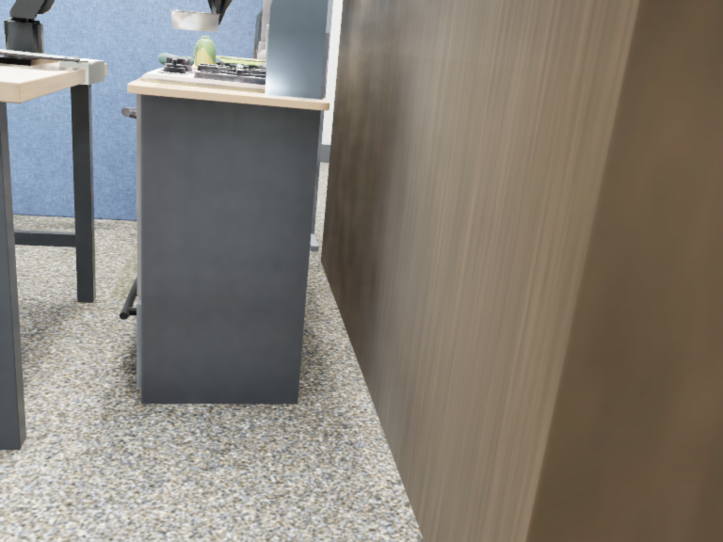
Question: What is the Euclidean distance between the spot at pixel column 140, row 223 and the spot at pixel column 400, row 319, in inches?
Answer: 17.2

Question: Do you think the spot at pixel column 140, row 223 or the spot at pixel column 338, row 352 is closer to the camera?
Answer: spot at pixel column 140, row 223

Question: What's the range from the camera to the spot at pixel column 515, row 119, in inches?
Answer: 25.9

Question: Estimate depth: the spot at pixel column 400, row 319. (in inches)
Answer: 41.8

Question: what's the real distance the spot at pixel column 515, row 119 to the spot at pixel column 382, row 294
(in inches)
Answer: 22.7

